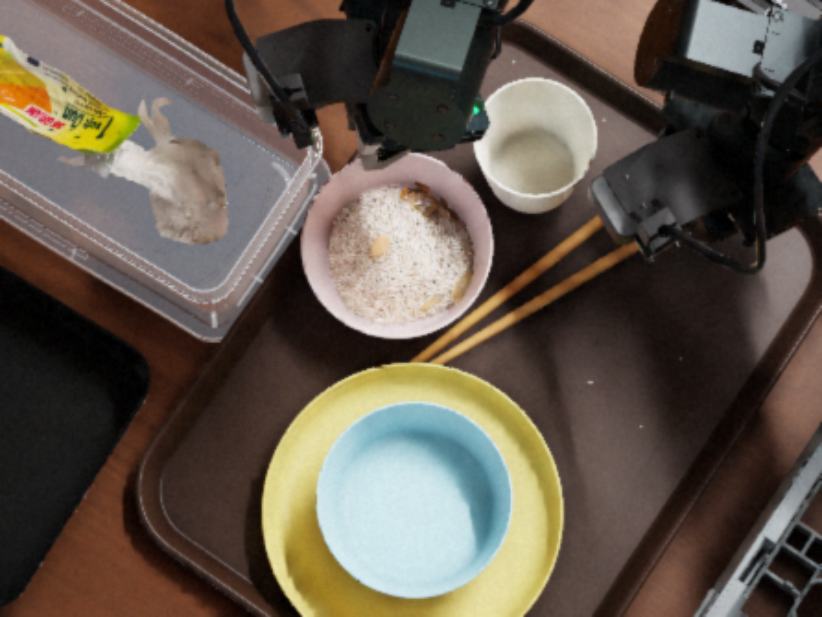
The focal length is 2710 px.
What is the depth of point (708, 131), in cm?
162.4
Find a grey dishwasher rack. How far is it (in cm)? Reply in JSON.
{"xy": [758, 540], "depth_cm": 157.5}
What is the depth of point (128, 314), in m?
1.727
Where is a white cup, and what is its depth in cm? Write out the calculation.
Location: (546, 166)
Endpoints: (517, 209), (553, 81)
Apparent size = √((553 - 517)² + (209 - 81)²) = 133 px
Physical size ≈ 8.6 cm
Depth = focal length × physical size / apparent size = 2710 × 8.6 / 133 = 175.2 cm
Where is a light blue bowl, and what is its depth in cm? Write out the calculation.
Location: (411, 466)
Endpoints: (413, 401), (413, 598)
Apparent size = 598 - 401 = 197 px
Physical size ≈ 11.8 cm
Depth = focal length × physical size / apparent size = 2710 × 11.8 / 197 = 162.3 cm
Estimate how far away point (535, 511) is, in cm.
167.7
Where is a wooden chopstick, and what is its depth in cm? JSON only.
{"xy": [546, 299], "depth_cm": 170.8}
